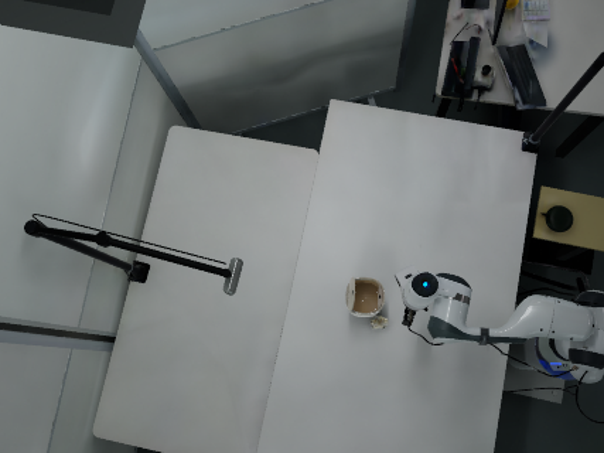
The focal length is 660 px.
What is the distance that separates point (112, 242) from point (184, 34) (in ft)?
3.476

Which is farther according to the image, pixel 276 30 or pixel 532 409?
pixel 532 409

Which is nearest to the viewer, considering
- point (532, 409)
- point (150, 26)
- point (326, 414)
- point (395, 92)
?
point (150, 26)

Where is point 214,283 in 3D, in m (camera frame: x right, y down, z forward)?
(-0.325, 0.212, 2.452)

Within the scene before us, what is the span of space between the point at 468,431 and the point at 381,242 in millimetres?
724

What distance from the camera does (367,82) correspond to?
3121 mm

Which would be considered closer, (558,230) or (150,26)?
(150,26)

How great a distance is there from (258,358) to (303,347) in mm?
168

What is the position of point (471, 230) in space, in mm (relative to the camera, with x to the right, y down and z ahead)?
(624, 13, 2427)

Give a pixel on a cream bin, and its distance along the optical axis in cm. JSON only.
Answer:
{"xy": [364, 300], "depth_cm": 239.6}

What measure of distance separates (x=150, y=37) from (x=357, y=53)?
928 millimetres

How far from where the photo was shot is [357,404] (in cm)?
232.9

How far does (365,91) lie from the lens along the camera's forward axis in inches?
126.65

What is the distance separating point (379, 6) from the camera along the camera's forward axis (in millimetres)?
2463

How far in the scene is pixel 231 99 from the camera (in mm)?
2893

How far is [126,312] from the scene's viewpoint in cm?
245.4

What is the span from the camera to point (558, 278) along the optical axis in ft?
10.233

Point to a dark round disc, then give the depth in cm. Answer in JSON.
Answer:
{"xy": [562, 217], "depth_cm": 244.5}

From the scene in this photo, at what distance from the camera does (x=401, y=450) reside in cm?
228.9
